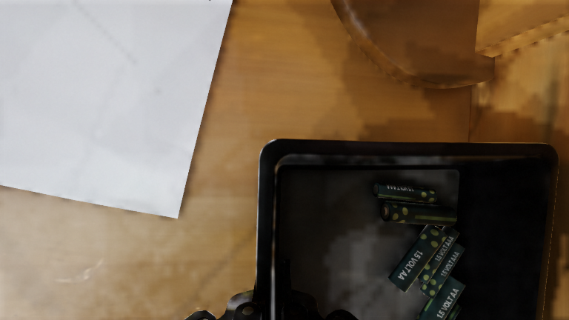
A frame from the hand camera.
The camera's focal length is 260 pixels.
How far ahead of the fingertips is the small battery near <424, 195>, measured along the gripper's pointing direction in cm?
2.6 centimeters

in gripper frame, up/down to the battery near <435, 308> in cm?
3.9 centimeters down

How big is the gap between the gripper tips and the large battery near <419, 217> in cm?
10.2 centimeters

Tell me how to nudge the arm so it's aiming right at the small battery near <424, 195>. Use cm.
10.2 centimeters to the right; 4.2 centimeters up

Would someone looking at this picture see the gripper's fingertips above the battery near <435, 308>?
yes

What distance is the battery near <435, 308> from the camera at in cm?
18.3 centimeters

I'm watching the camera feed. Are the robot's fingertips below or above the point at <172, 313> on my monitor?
above

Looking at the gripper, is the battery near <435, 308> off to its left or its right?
right

